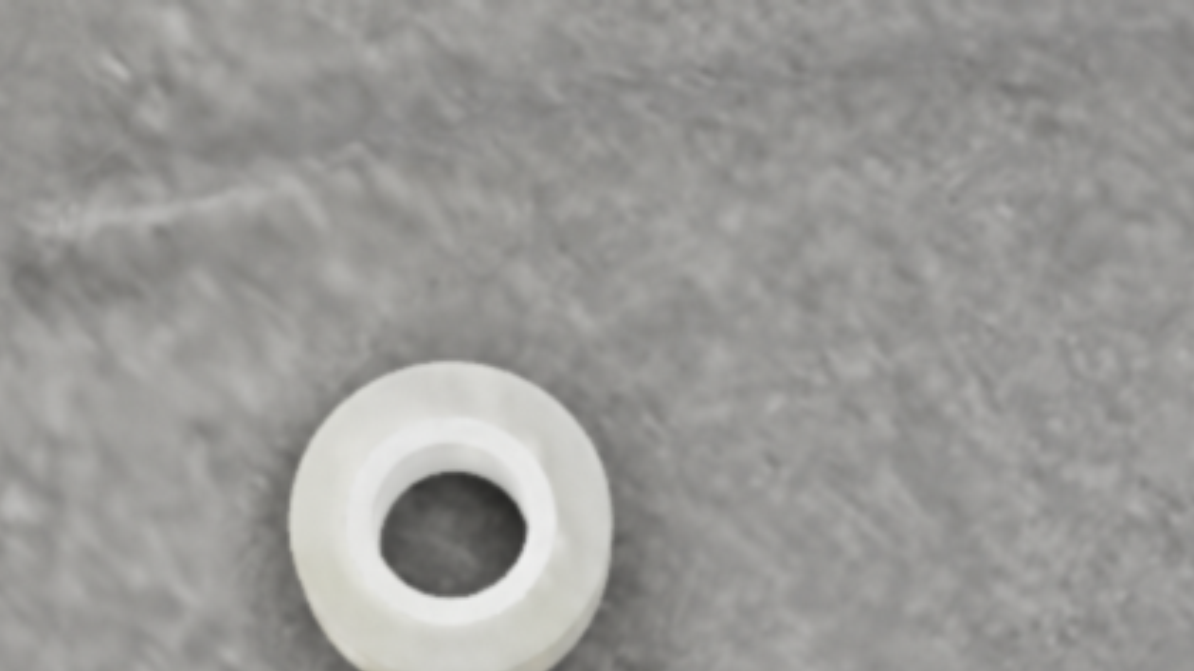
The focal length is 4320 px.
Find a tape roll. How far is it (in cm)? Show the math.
Pixel: (567, 547)
Endpoints: (289, 531), (611, 531)
Size in the image = 611 − 289 = 322 px
Real size ≈ 5.3 cm
Distance = focal length × real size ÷ size in the image = 4320 × 5.3 ÷ 322 = 71.1 cm
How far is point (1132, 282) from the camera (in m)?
0.746
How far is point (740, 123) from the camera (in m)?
0.743
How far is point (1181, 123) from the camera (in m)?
0.750
